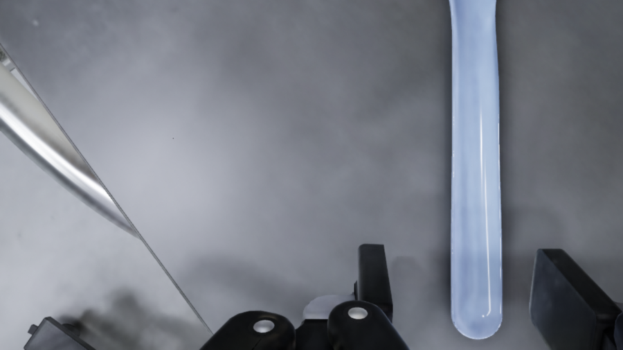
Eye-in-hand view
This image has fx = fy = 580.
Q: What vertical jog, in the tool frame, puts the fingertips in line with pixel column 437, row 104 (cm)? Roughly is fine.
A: up 4
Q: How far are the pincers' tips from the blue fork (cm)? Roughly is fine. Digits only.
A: 4
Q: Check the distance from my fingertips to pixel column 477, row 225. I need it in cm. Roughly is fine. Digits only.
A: 3
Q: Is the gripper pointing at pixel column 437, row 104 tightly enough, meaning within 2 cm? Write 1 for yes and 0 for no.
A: 0
